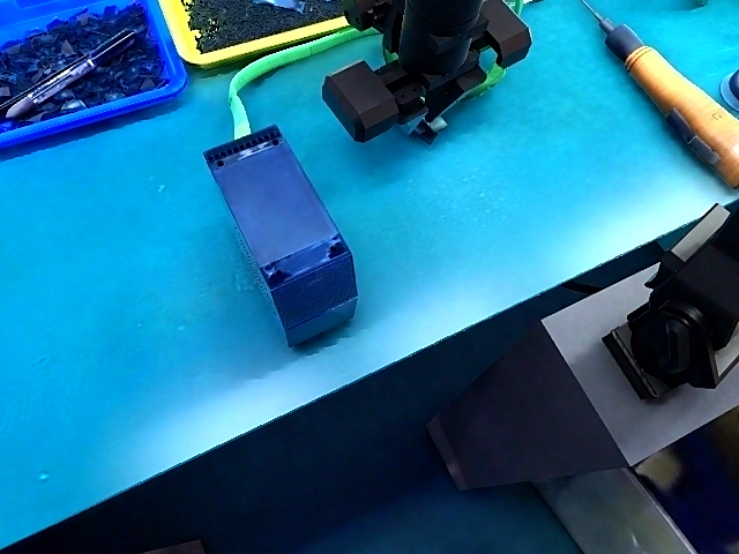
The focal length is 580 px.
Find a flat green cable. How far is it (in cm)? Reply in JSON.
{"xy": [299, 50], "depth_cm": 60.5}
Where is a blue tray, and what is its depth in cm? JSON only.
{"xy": [14, 137], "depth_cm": 53.1}
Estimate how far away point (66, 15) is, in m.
0.616
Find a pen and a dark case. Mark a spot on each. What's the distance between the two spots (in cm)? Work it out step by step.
Pen: at (129, 37), depth ≈ 58.5 cm
Dark case: at (274, 218), depth ≈ 41.7 cm
Gap in the image plane ≈ 26.3 cm
Depth gap = 58.5 − 41.7 = 16.8 cm
Total distance = √(gap in the image plane² + depth gap²) = √(26.3² + 16.8²) = 31.2 cm
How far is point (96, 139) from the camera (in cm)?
56.6
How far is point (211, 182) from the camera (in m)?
0.555
